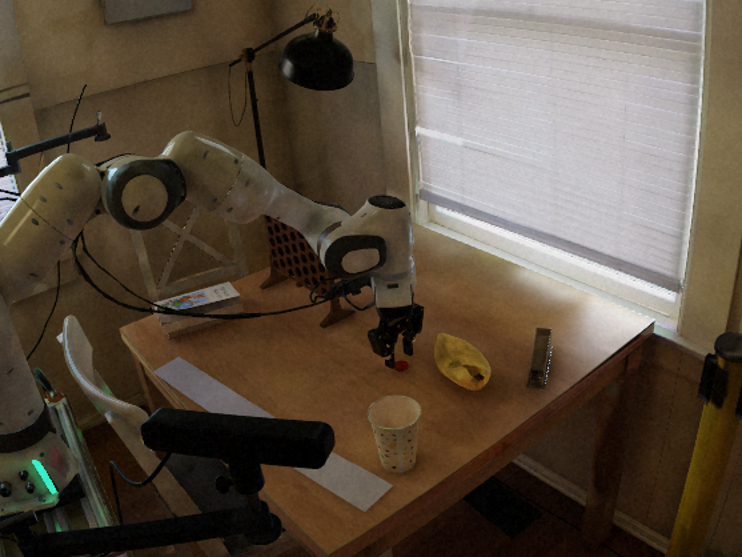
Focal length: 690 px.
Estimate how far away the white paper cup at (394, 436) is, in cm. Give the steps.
Physical span ≈ 13.2 cm
Endpoints: (394, 396), (394, 473)
Span in the image = 473 - 396 = 77 px
Distance = focal length * physical span / span in the image = 690 * 13.2 / 77 = 118.3 cm
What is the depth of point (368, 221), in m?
1.200
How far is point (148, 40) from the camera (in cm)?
212.2
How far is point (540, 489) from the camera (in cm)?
195.9
